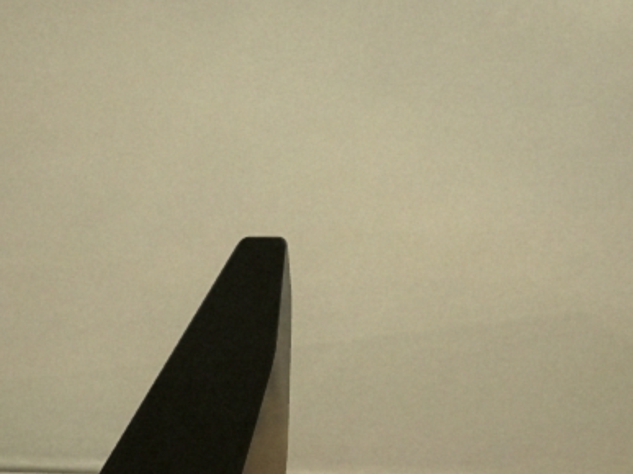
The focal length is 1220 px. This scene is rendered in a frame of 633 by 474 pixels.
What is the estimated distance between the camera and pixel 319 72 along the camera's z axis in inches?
6.35

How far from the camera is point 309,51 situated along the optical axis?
0.521 feet

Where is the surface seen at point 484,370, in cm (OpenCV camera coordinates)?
(2.8, 2.2, 20.6)

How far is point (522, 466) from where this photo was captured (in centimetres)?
22.6

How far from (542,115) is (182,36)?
0.163 feet

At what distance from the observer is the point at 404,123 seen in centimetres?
16.7

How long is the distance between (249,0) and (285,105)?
0.018 meters

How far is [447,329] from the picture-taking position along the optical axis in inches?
7.81

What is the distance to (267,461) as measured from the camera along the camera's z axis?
98 millimetres

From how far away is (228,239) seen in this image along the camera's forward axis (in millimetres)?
186

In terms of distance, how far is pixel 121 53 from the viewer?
161mm

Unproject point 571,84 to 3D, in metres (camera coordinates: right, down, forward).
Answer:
(0.034, -0.020, 0.160)

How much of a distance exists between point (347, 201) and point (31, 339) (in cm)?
6.3

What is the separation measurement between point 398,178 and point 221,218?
0.028 m

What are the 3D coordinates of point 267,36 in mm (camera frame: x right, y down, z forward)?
(-6, -26, 158)

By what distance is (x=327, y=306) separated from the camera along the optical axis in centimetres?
19.6
